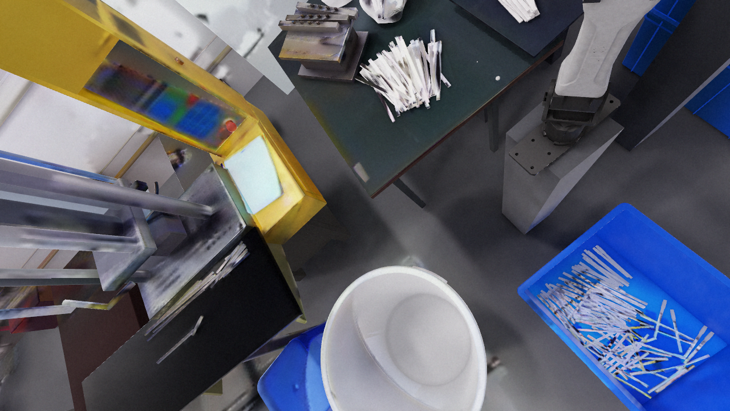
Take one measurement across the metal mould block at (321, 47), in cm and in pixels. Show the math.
Physical size ≈ 23.1 cm
Opposite edges: (283, 44), (364, 52)
Apparent size = sqrt((364 - 283)^2 + (52 - 44)^2) = 81 px
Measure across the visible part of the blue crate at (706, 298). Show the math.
Physical size ≈ 46.0 cm
Opposite edges: (596, 375), (711, 264)
Apparent size = sqrt((711 - 596)^2 + (375 - 264)^2) = 160 px
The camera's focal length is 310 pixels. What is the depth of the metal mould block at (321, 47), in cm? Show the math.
Depth = focal length * physical size / apparent size = 310 * 23.1 / 81 = 88.4 cm
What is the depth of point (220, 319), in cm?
92.1
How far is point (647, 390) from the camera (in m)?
1.179
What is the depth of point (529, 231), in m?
1.443
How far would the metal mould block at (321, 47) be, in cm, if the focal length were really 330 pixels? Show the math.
Depth = focal length * physical size / apparent size = 330 * 23.1 / 81 = 94.1 cm
